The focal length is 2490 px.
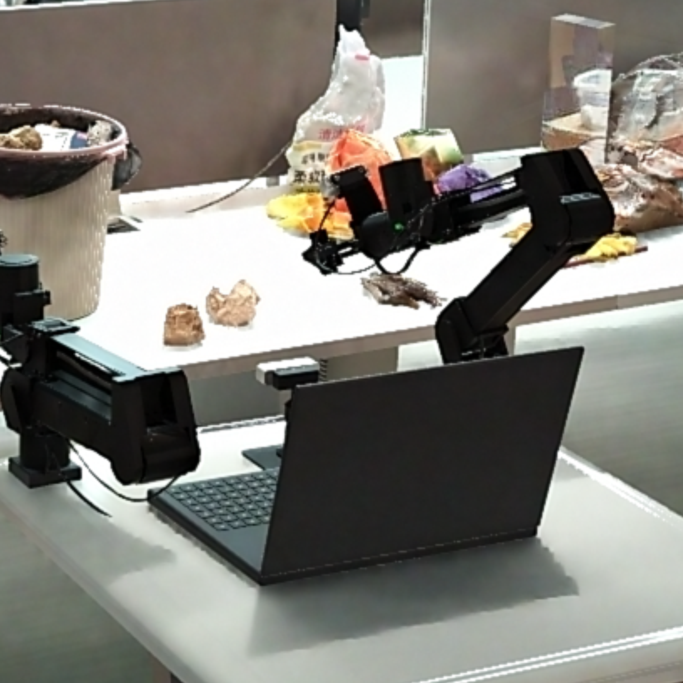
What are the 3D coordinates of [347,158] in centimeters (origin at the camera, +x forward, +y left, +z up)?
(391.7, -0.9, 28.8)

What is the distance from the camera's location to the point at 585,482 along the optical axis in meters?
3.003

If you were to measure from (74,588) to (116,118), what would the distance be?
0.893 metres

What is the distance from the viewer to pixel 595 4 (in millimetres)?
4419

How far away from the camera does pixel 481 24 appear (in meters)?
4.293

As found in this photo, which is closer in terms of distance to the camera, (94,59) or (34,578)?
(94,59)

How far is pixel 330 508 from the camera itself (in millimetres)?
2647

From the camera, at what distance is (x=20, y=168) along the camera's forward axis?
10.941ft

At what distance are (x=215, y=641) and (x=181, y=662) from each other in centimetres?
4.2

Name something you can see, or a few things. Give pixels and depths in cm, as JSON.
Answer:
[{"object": "laptop", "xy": [499, 437], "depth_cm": 271.7}, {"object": "crumpled paper trash", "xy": [236, 305], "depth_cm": 347.8}, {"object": "round pink-rimmed container", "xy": [118, 149], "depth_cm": 339.1}]

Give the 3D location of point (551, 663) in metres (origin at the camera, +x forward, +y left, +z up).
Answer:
(2.524, -0.211, -0.324)

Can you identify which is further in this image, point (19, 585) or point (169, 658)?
point (19, 585)

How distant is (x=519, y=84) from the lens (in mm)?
4379

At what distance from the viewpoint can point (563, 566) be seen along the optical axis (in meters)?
2.757

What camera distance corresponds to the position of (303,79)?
4.127 meters

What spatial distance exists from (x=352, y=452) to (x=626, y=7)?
2.037 meters

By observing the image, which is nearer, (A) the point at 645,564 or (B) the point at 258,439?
(A) the point at 645,564

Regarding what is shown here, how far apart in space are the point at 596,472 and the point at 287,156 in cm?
114.6
